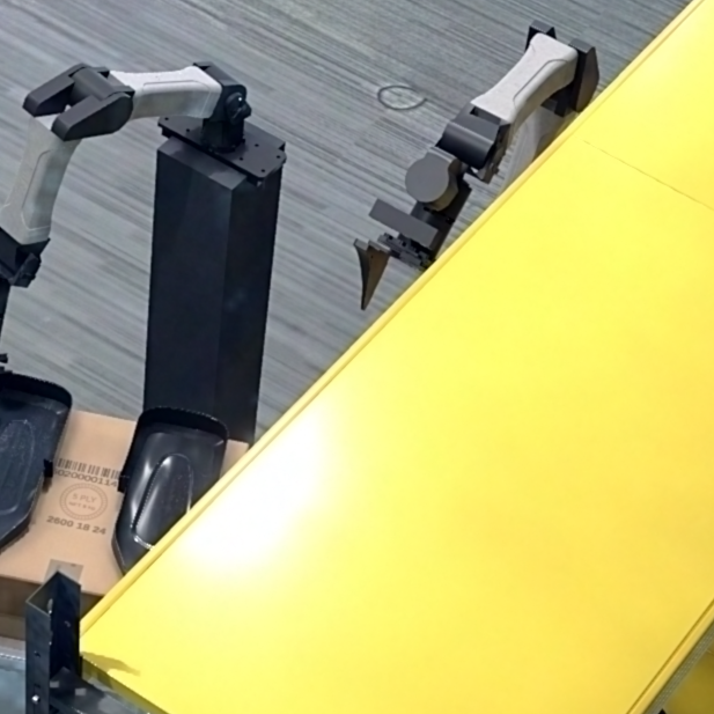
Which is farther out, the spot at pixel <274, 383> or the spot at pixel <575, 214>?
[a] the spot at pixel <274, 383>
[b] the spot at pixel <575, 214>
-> [a] the spot at pixel <274, 383>
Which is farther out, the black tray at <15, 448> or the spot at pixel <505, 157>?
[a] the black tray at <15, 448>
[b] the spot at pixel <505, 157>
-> [b] the spot at pixel <505, 157>
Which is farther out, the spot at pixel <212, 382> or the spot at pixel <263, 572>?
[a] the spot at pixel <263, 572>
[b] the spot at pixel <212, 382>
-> [b] the spot at pixel <212, 382>
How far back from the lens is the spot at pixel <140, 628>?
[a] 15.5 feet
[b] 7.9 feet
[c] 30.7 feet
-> [b] 7.9 feet
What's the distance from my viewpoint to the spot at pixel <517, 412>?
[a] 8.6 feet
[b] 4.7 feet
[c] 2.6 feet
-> [a] 8.6 feet
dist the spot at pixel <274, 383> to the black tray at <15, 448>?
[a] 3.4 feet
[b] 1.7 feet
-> [a] 3.4 feet
